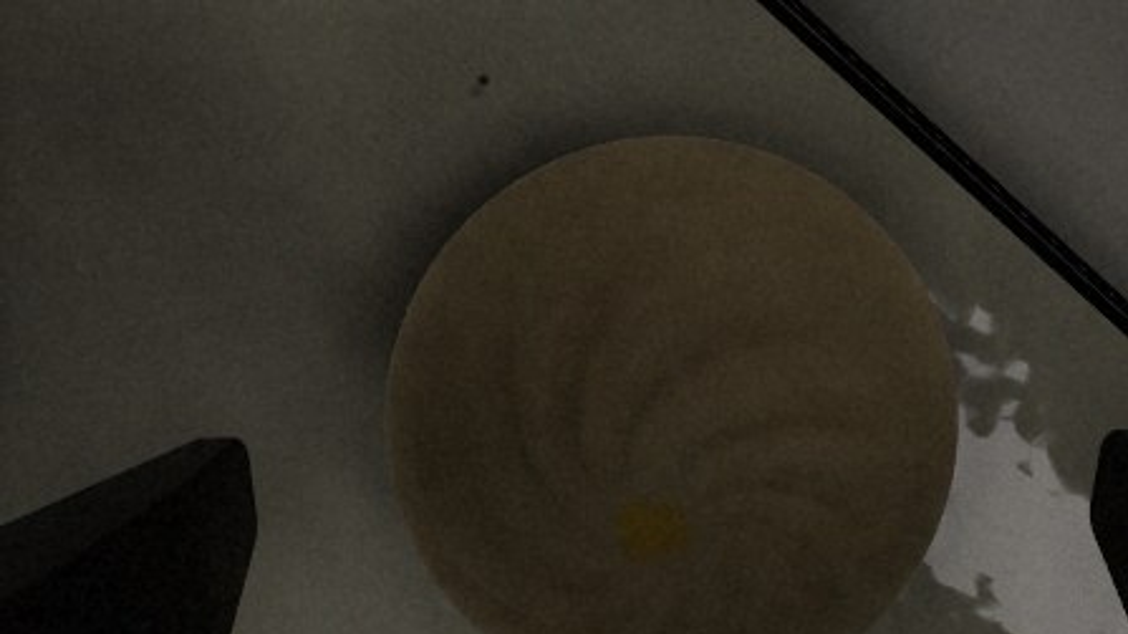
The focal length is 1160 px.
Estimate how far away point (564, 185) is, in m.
0.111
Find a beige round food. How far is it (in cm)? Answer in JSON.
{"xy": [760, 476], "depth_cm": 10.2}
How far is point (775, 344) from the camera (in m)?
0.102
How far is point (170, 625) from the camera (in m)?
0.089
